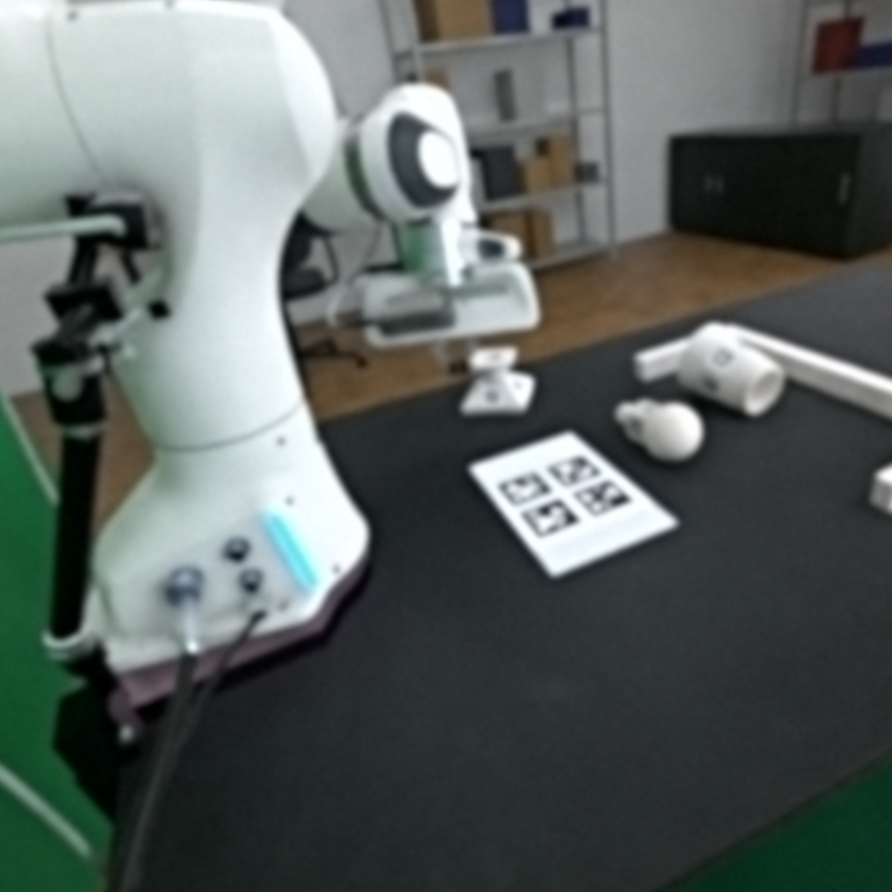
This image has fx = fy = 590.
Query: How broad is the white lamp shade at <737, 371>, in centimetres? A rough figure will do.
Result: 7
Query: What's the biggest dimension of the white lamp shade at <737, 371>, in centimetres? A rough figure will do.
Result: 12
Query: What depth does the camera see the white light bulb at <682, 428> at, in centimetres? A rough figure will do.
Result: 61
